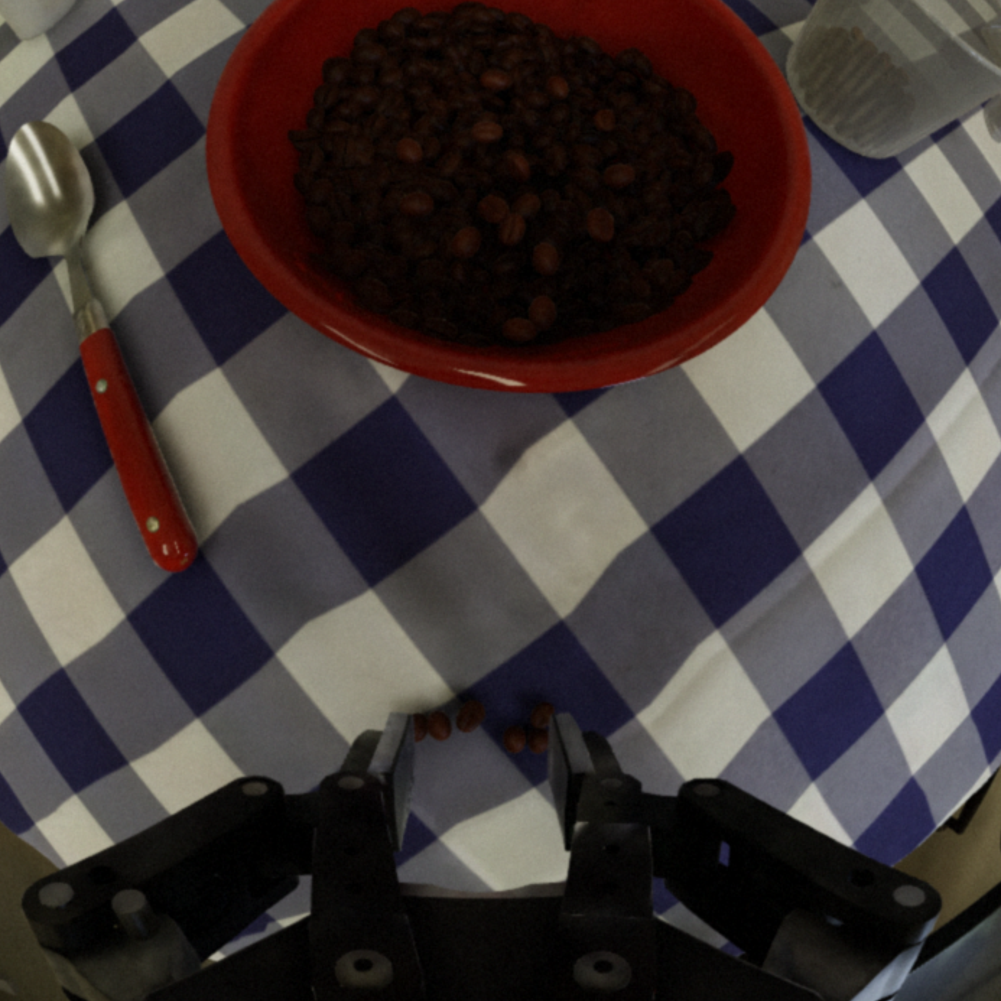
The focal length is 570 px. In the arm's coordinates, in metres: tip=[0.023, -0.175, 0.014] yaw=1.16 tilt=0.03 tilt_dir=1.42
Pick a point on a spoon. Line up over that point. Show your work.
Spoon: at (46, 176)
Going straight down, the gripper lands at: (480, 716)
Gap right in the picture ~ -0.176 m
Gap up in the picture ~ 0.193 m
Picture right, in the arm's axes = (cos(yaw), sin(yaw)) = (cos(1.16), sin(1.16)) = (0.399, 0.917)
Picture up, in the arm's axes = (-sin(yaw), cos(yaw)) = (-0.917, 0.399)
Move = gap right * picture right + gap up * picture up = -0.176 * (0.399, 0.917) + 0.193 * (-0.917, 0.399) = (-0.247, -0.084) m
Target = tip + move = (0.023, -0.175) + (-0.247, -0.084) = (-0.224, -0.259) m
Distance to move = sqrt((-0.247)**2 + (-0.084)**2) = 0.261 m
Lined up already (within 0.02 m)? 0.261 >= 0.02, so no
